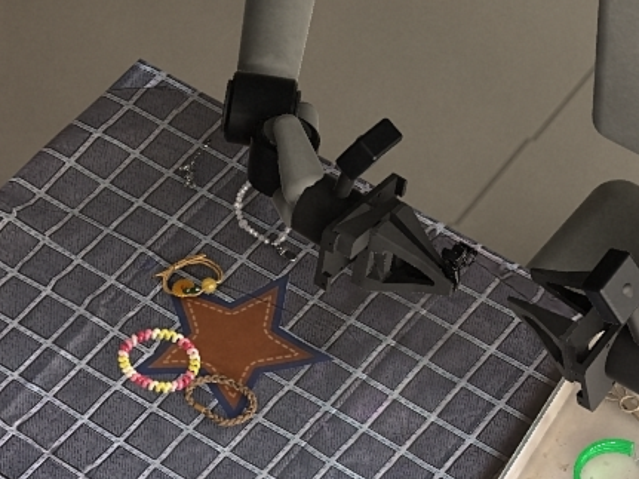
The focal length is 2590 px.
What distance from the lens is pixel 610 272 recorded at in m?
1.92

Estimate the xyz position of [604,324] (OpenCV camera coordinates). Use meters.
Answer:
(0.219, 0.065, 1.987)

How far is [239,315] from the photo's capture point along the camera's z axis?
228.3cm

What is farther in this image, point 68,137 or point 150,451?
point 68,137

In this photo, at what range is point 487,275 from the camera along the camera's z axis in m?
2.30

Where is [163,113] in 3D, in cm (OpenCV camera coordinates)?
(-14.7, -11.9, 244.0)

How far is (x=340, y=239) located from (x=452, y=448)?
22.4cm

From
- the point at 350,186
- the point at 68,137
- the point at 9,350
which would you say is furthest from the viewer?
the point at 68,137

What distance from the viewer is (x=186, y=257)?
7.637 feet

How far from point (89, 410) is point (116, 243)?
0.18 meters

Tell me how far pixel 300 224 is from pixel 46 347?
28.0 centimetres

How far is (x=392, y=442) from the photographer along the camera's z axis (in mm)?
2191

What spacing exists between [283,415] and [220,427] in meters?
0.06

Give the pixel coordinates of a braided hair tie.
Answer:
(206, 378)

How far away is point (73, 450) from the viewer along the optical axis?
2.20 metres

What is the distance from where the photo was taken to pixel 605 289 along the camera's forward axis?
6.279 ft

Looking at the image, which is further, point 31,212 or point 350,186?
point 31,212

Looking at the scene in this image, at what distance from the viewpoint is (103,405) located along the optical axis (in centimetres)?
222.8
